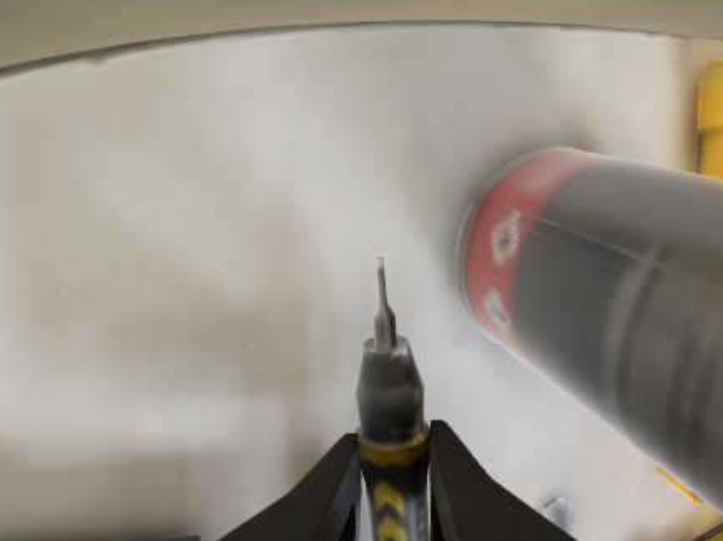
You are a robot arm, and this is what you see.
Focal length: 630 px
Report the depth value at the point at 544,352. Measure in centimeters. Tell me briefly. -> 11.5 centimetres or so.
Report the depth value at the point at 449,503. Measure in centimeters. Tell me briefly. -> 7.9 centimetres or so.
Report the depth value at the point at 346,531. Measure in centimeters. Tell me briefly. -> 11.1 centimetres or so.
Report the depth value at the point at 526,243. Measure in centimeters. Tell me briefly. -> 11.9 centimetres or so.
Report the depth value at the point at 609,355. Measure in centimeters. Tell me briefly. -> 9.3 centimetres or so.
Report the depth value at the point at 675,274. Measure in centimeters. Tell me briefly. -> 8.3 centimetres or so.
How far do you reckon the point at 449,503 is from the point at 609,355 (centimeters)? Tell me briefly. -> Around 3.6 centimetres, point to point.
